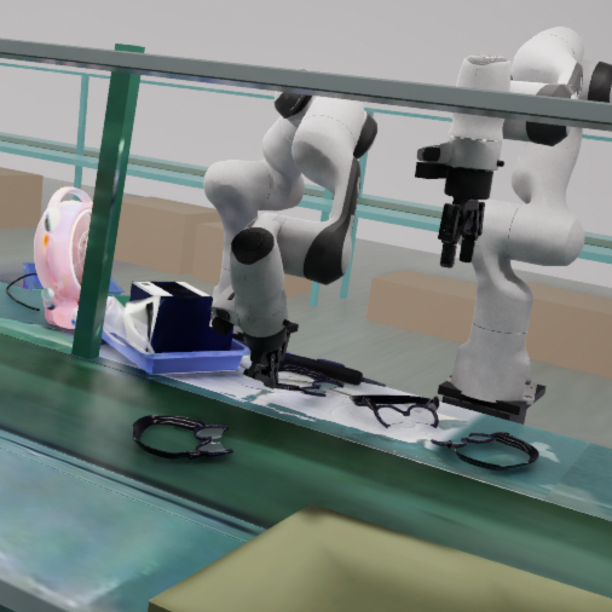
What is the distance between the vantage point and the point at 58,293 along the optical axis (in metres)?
1.993

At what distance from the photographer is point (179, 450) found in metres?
1.417

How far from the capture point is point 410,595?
1.020 m

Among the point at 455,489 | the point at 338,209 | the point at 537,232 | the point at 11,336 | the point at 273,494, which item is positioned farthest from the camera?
the point at 11,336

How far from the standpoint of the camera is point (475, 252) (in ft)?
6.066

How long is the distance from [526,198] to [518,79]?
25.7 centimetres

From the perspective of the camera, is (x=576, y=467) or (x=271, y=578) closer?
(x=271, y=578)

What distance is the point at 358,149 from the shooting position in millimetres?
1836

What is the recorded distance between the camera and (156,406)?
159.8 centimetres

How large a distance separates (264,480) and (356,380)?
54.8 cm

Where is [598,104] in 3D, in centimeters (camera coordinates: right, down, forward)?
(27.6, -19.0, 89.4)

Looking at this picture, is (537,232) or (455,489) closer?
(455,489)

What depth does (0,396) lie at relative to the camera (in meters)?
1.547

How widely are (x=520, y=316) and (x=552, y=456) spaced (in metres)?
0.327

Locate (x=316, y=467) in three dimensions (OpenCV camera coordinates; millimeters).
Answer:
(16, 248, 1425)

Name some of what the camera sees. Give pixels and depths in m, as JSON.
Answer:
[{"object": "blue tray", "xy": [148, 359], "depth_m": 1.751}]

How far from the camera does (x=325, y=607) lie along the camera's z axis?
97.1cm

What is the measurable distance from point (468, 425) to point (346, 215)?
0.468 metres
